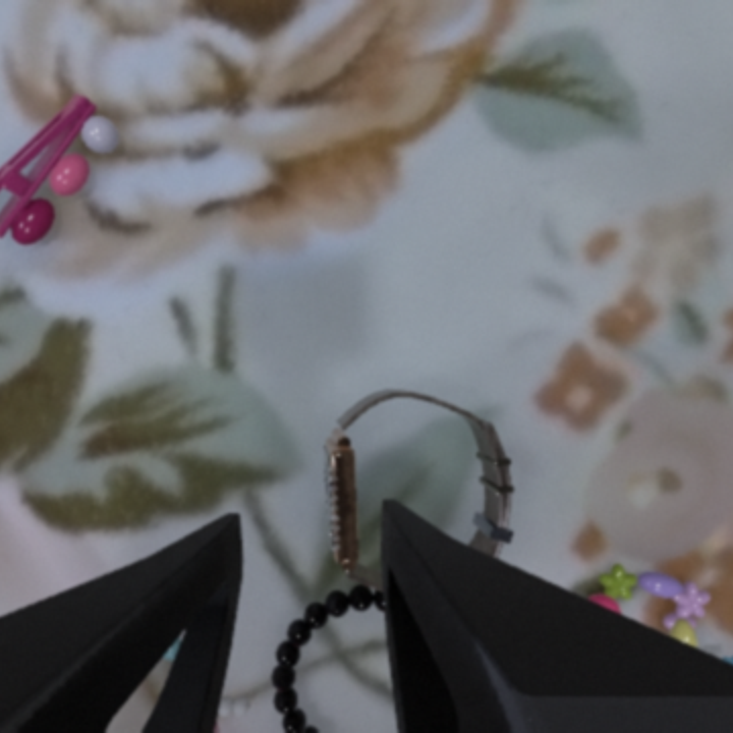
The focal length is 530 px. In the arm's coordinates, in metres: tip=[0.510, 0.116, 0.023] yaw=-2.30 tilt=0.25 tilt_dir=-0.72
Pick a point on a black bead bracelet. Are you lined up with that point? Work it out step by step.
Black bead bracelet: at (286, 664)
Going straight down, the gripper lands at: (321, 468)
Offset right in the picture: about -0.010 m
Offset up in the picture: about -0.059 m
Picture right, in the arm's axes = (cos(yaw), sin(yaw)) = (cos(-2.30), sin(-2.30)) = (-0.666, -0.746)
Picture up, in the arm's axes = (-sin(yaw), cos(yaw)) = (0.746, -0.666)
Move = offset right * picture right + offset up * picture up = -0.010 * (-0.666, -0.746) + (-0.059) * (0.746, -0.666) = (-0.037, 0.047) m
Target = tip + move = (0.510, 0.116) + (-0.037, 0.047) = (0.473, 0.163) m
Length of the move = sqrt((-0.037)^2 + 0.047^2) = 0.060 m
Lined up (within 0.02 m)? 0.060 >= 0.02, so no
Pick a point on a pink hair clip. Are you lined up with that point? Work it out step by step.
Pink hair clip: at (64, 131)
Going straight down, the gripper lands at: (321, 468)
Offset right in the picture: about -0.076 m
Offset up in the picture: about 0.103 m
Picture right, in the arm's axes = (cos(yaw), sin(yaw)) = (cos(-2.30), sin(-2.30)) = (-0.666, -0.746)
Picture up, in the arm's axes = (-sin(yaw), cos(yaw)) = (0.746, -0.666)
Move = offset right * picture right + offset up * picture up = -0.076 * (-0.666, -0.746) + 0.103 * (0.746, -0.666) = (0.127, -0.012) m
Target = tip + move = (0.510, 0.116) + (0.127, -0.012) = (0.637, 0.104) m
Length of the move = sqrt(0.127^2 + (-0.012)^2) = 0.128 m
Lined up (within 0.02 m)? 0.128 >= 0.02, so no
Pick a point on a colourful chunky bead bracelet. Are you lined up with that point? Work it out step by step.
Colourful chunky bead bracelet: at (691, 597)
Going straight down, the gripper lands at: (321, 468)
Offset right in the picture: about 0.115 m
Offset up in the picture: about -0.038 m
Picture right, in the arm's axes = (cos(yaw), sin(yaw)) = (cos(-2.30), sin(-2.30)) = (-0.666, -0.746)
Picture up, in the arm's axes = (-sin(yaw), cos(yaw)) = (0.746, -0.666)
Move = offset right * picture right + offset up * picture up = 0.115 * (-0.666, -0.746) + (-0.038) * (0.746, -0.666) = (-0.105, -0.060) m
Target = tip + move = (0.510, 0.116) + (-0.105, -0.060) = (0.405, 0.056) m
Length of the move = sqrt((-0.105)^2 + (-0.060)^2) = 0.121 m
Lined up (within 0.02 m)? 0.121 >= 0.02, so no
